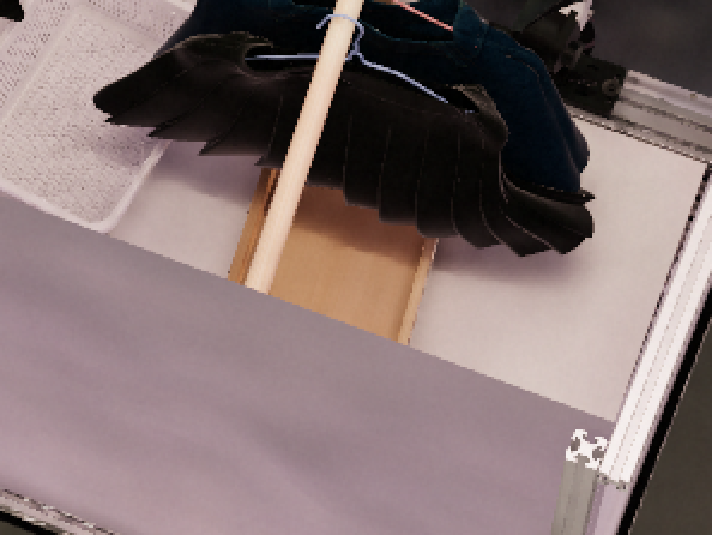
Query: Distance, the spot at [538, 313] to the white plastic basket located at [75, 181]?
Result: ~2.1 feet
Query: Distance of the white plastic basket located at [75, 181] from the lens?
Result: ~12.1 feet
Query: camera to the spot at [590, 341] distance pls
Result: ~11.8 feet
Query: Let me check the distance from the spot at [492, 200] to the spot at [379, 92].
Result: ~0.7 feet
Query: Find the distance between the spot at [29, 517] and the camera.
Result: ~11.6 feet
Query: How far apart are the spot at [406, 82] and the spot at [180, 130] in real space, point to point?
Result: ~1.1 feet
